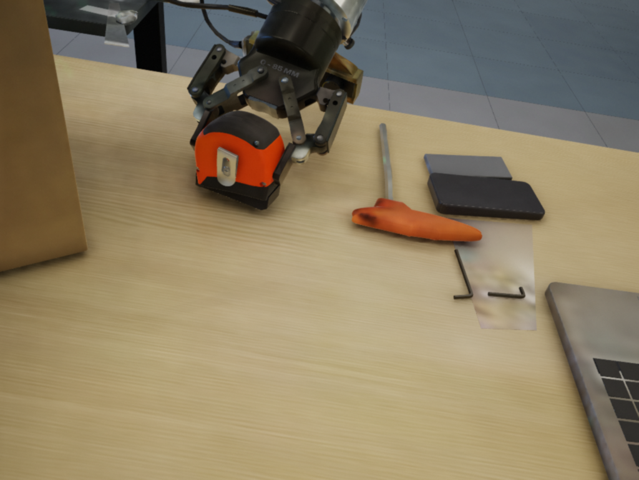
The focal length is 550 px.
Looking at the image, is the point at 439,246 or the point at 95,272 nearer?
the point at 95,272

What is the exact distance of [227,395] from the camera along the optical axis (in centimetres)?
37.8

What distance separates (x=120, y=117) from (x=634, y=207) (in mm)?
594

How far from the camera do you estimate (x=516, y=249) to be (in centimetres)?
54.0

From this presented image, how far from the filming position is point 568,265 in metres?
0.533

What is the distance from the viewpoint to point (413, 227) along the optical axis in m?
0.520

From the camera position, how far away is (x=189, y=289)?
1.463 feet

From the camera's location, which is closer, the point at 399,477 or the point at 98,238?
the point at 399,477

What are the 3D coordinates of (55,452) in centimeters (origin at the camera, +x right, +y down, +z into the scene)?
(-15.9, 12.8, 33.3)

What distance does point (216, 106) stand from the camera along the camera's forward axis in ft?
1.717

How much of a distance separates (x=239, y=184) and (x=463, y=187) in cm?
24.0

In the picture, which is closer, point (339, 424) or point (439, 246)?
point (339, 424)

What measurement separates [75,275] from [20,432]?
0.136 m

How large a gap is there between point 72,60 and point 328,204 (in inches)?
16.35

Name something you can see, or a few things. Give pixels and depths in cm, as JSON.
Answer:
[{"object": "phone", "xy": [525, 202], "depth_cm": 58.6}]

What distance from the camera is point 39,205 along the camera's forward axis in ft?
1.346

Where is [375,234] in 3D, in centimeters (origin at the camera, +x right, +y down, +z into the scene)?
(5.4, -0.5, 52.9)

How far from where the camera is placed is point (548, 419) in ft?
1.304
